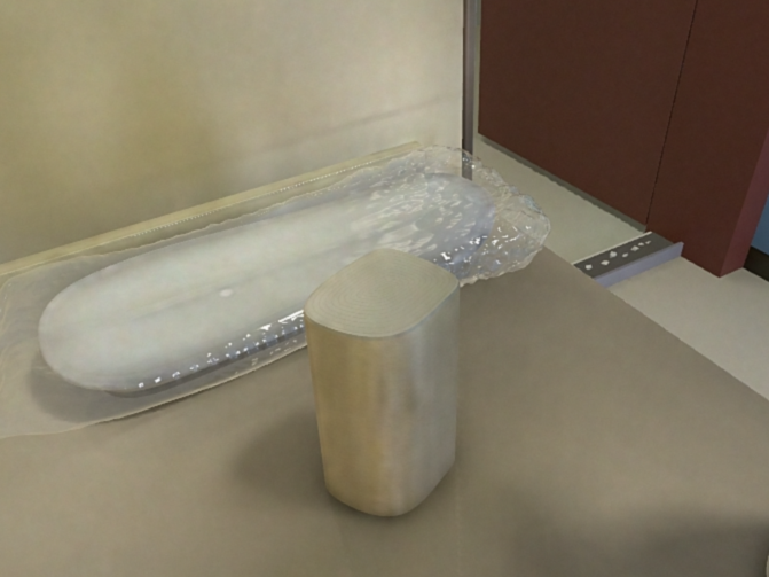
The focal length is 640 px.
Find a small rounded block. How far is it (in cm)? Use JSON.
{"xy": [393, 328], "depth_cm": 21.5}
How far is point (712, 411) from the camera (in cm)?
30.9
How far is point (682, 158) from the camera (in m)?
1.693
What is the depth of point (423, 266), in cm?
24.1
